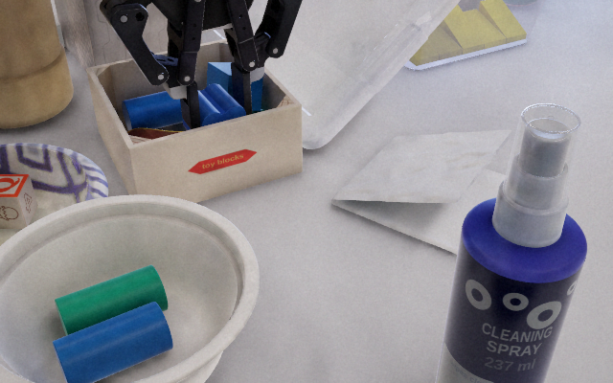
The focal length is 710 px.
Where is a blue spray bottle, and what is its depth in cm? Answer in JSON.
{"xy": [540, 260], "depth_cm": 27.8}
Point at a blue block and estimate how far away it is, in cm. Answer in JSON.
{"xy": [96, 364], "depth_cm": 37.7}
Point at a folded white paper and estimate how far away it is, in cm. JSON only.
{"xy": [429, 196], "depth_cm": 47.6}
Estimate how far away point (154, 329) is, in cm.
39.0
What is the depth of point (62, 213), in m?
0.427
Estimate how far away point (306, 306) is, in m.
0.447
